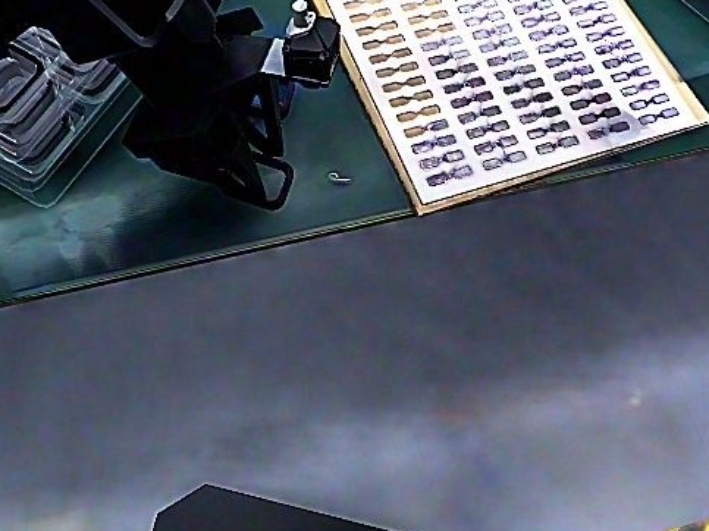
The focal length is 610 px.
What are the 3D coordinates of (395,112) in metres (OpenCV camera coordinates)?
(0.029, -0.120, 0.505)

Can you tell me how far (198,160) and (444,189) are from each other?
0.195 m

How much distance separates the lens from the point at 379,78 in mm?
515

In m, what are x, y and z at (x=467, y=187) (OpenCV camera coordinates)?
(0.083, -0.058, 0.489)

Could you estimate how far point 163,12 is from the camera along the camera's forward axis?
32.3 cm

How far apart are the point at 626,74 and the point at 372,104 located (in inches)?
8.60

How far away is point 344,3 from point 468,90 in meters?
0.130

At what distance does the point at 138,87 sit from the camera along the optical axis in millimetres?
356

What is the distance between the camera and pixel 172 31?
0.327 m

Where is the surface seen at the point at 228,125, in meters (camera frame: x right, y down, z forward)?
(-0.077, -0.083, 0.366)

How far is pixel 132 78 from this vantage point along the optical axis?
34.9 cm

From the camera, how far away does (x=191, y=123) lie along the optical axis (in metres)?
0.350

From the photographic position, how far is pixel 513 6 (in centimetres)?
56.9

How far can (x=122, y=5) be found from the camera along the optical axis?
0.984 ft

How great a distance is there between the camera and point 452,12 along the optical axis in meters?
0.555

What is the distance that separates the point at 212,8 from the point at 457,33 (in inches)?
10.13
